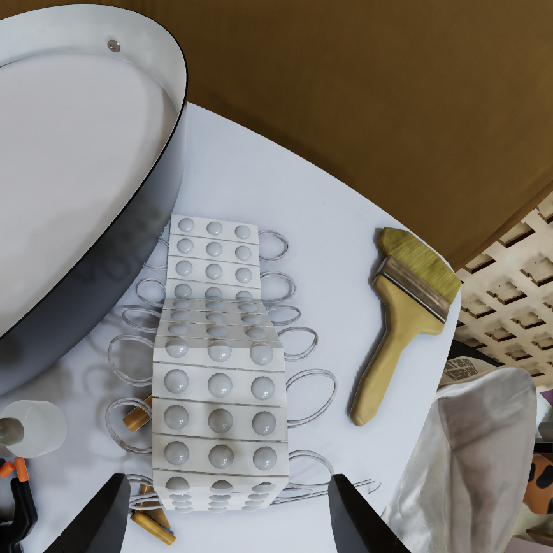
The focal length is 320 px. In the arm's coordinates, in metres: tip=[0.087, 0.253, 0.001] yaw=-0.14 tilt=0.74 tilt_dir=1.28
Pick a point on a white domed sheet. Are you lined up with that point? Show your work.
White domed sheet: pixel (204, 394)
Spot straight below the gripper: (215, 457)
Gap right in the picture ≈ -0.005 m
Gap up in the picture ≈ 0.036 m
Picture right, in the arm's axes = (cos(yaw), sin(yaw)) = (cos(-0.14), sin(-0.14)) = (0.990, -0.140)
Picture up, in the arm's axes = (-sin(yaw), cos(yaw)) = (0.140, 0.990)
Move = gap right × picture right + gap up × picture up = -0.005 × (0.990, -0.140) + 0.036 × (0.140, 0.990) = (0.000, 0.036) m
Goal = tip + move = (0.087, 0.253) + (0.000, 0.036) = (0.087, 0.289) m
Length of the move = √(0.000² + 0.036²) = 0.036 m
Lined up (within 0.02 m)? 0.036 ≥ 0.02, so no
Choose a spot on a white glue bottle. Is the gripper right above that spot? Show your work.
White glue bottle: pixel (32, 416)
Spot straight below the gripper: (215, 457)
Gap right in the picture ≈ -0.120 m
Gap up in the picture ≈ 0.014 m
Picture right, in the arm's axes = (cos(yaw), sin(yaw)) = (cos(-0.14), sin(-0.14)) = (0.990, -0.140)
Picture up, in the arm's axes = (-sin(yaw), cos(yaw)) = (0.140, 0.990)
Move = gap right × picture right + gap up × picture up = -0.120 × (0.990, -0.140) + 0.014 × (0.140, 0.990) = (-0.117, 0.031) m
Goal = tip + move = (0.087, 0.253) + (-0.117, 0.031) = (-0.030, 0.284) m
Length of the move = √((-0.117)² + 0.031²) = 0.121 m
Lined up (within 0.02 m)? 0.121 ≥ 0.02, so no
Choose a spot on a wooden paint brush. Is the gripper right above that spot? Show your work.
Wooden paint brush: pixel (418, 274)
Spot straight below the gripper: (215, 457)
Gap right in the picture ≈ 0.203 m
Gap up in the picture ≈ 0.145 m
Picture right, in the arm's axes = (cos(yaw), sin(yaw)) = (cos(-0.14), sin(-0.14)) = (0.990, -0.140)
Picture up, in the arm's axes = (-sin(yaw), cos(yaw)) = (0.140, 0.990)
Move = gap right × picture right + gap up × picture up = 0.203 × (0.990, -0.140) + 0.145 × (0.140, 0.990) = (0.221, 0.115) m
Goal = tip + move = (0.087, 0.253) + (0.221, 0.115) = (0.308, 0.368) m
Length of the move = √(0.221² + 0.115²) = 0.249 m
Lined up (within 0.02 m)? 0.249 ≥ 0.02, so no
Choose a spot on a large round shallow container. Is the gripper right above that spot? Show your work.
Large round shallow container: pixel (62, 114)
Spot straight below the gripper: (215, 457)
Gap right in the picture ≈ -0.183 m
Gap up in the picture ≈ 0.336 m
Picture right, in the arm's axes = (cos(yaw), sin(yaw)) = (cos(-0.14), sin(-0.14)) = (0.990, -0.140)
Picture up, in the arm's axes = (-sin(yaw), cos(yaw)) = (0.140, 0.990)
Move = gap right × picture right + gap up × picture up = -0.183 × (0.990, -0.140) + 0.336 × (0.140, 0.990) = (-0.134, 0.358) m
Goal = tip + move = (0.087, 0.253) + (-0.134, 0.358) = (-0.047, 0.611) m
Length of the move = √((-0.134)² + 0.358²) = 0.382 m
Lined up (within 0.02 m)? 0.382 ≥ 0.02, so no
